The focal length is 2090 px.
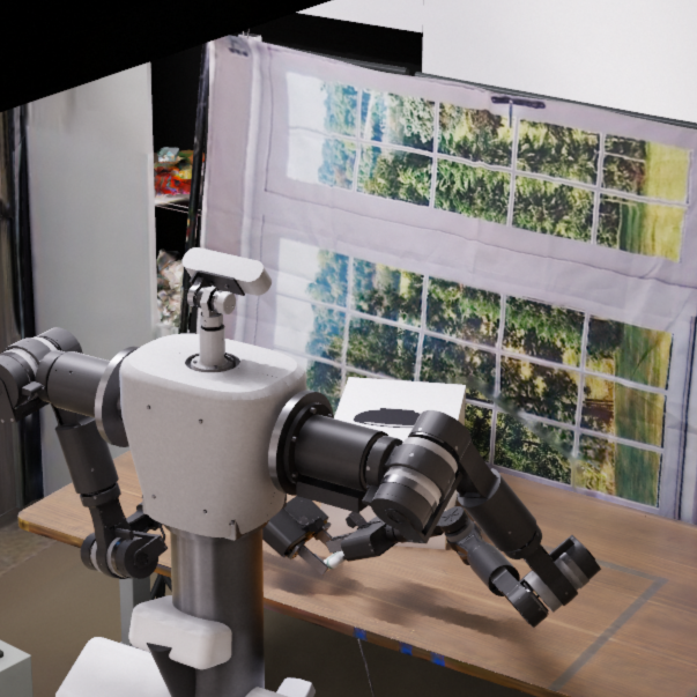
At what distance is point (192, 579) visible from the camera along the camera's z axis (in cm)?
358.6

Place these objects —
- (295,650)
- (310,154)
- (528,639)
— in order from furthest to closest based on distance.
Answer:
(295,650) → (310,154) → (528,639)

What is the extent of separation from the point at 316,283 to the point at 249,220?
0.740 ft

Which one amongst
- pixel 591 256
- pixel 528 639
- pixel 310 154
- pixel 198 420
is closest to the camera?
pixel 198 420

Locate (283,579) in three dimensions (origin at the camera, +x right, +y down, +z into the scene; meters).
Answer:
(-0.127, 0.455, 4.129)

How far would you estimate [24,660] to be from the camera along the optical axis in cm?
492.8

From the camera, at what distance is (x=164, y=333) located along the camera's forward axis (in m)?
5.94

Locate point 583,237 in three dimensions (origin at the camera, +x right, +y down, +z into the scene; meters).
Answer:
(0.486, -0.230, 4.325)

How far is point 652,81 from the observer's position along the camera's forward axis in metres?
4.88

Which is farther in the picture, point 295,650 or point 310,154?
point 295,650

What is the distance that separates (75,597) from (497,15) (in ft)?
6.64

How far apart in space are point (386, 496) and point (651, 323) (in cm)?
117.6

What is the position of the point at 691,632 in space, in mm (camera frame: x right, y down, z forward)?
(649, 538, 3940)

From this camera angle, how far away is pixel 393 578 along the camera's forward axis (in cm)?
413.4

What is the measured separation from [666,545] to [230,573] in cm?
109.9

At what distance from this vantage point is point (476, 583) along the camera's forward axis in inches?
162.13

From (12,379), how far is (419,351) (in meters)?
1.22

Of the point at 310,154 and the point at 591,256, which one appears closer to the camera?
the point at 591,256

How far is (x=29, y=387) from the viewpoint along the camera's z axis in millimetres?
3659

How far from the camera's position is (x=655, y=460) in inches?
171.77

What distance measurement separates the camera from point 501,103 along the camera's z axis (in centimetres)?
435.9

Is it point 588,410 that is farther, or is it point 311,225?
point 311,225

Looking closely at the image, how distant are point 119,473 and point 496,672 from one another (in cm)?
112.5
